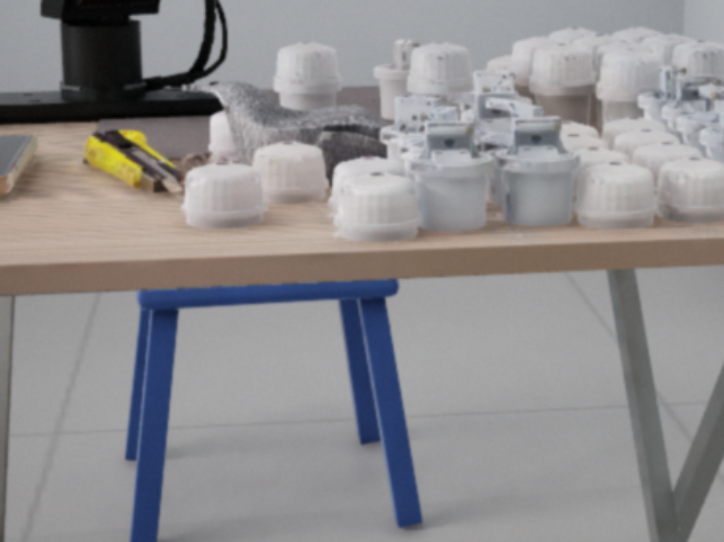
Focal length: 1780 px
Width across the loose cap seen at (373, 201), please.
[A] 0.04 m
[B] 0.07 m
A
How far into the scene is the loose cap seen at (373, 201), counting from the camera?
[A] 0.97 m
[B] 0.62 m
A
